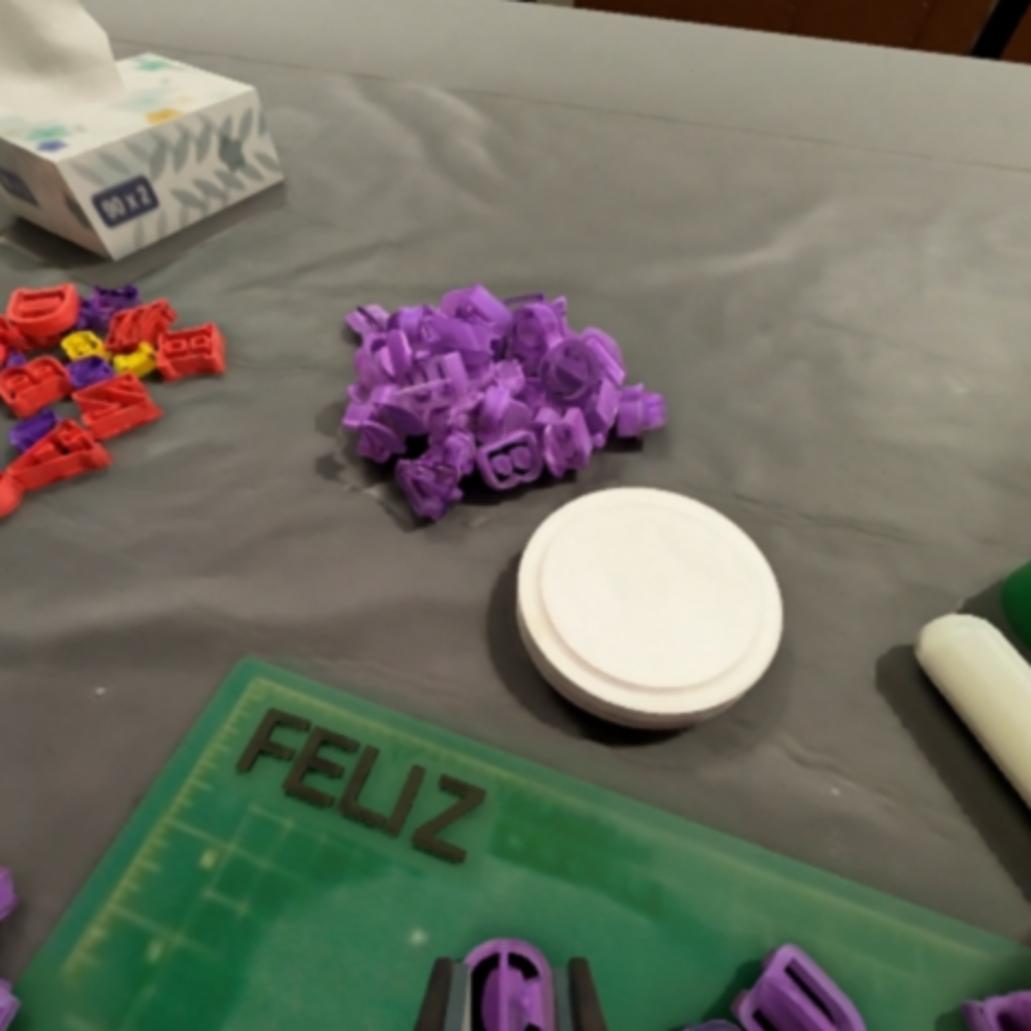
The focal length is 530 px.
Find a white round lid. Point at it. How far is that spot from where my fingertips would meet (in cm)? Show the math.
Where the fingertips would meet: at (511, 1015), depth ≈ 10.2 cm
White round lid: at (591, 622), depth ≈ 19.3 cm
Forward = object depth − fingertip depth = 19.3 − 10.2 = 9.1 cm
Right of the fingertips ≈ 2.9 cm
Down from the fingertips ≈ -7.0 cm
Distance = √(forward² + right² + down²) = √(9.1² + 2.9² + (-7.0)²) = 11.8 cm
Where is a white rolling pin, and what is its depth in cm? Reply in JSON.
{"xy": [968, 657], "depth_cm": 18.2}
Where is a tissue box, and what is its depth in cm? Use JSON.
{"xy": [138, 179], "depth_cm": 33.9}
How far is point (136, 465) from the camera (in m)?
0.256
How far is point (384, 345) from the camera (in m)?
0.261
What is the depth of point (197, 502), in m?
0.245
